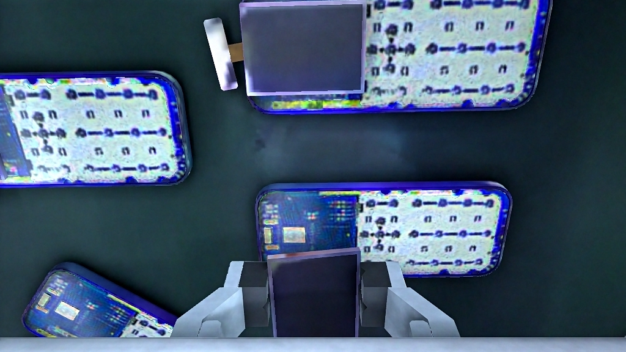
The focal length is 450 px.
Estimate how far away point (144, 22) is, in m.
0.174
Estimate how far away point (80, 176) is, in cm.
19.2
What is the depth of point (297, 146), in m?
0.196
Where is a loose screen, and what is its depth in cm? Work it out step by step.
Position in the image: (306, 32)
Opposite edges: (210, 50), (365, 46)
Size in the image = sqrt((365 - 210)**2 + (50 - 46)**2) = 155 px
Actual size ~ 5.8 cm
Depth = focal length * actual size / size in the image = 450 * 5.8 / 155 = 16.8 cm
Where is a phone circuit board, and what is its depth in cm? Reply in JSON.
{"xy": [38, 149], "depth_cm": 18.7}
